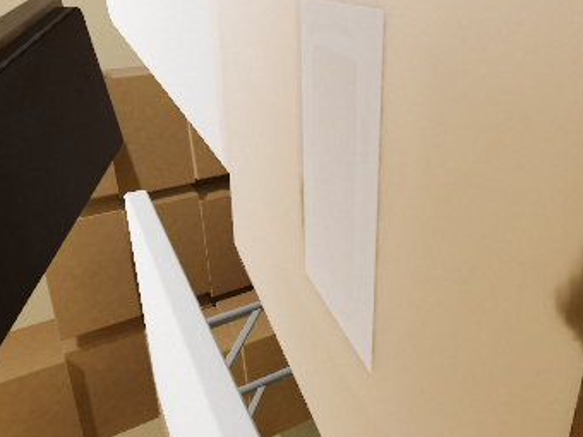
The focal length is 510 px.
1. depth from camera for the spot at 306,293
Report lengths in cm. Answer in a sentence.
The spot at 306,293 is at a depth of 19.2 cm.
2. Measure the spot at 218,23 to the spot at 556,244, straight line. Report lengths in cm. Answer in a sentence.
From the spot at 218,23 to the spot at 556,244 it is 24.2 cm.
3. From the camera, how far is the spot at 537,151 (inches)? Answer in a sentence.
Relative to the camera, the spot at 537,151 sits at a depth of 2.6 in.
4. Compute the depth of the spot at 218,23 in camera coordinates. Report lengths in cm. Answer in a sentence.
Seen from the camera, the spot at 218,23 lies at a depth of 26.9 cm.
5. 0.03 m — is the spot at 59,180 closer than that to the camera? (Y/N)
N
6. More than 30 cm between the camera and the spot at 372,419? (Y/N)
N
